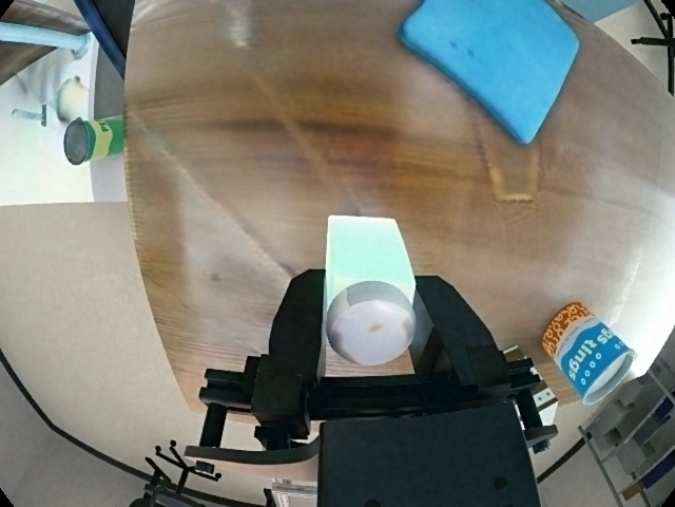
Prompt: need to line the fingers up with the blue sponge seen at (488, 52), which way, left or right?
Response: Right

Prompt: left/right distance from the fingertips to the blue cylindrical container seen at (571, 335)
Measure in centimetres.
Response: 20.0 cm to the right

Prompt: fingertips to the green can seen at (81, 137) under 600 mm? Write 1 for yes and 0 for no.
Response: 1

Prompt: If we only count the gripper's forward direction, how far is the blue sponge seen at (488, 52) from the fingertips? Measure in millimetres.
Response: Roughly 97 mm

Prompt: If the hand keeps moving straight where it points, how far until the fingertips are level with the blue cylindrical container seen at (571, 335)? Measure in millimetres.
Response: Roughly 29 mm

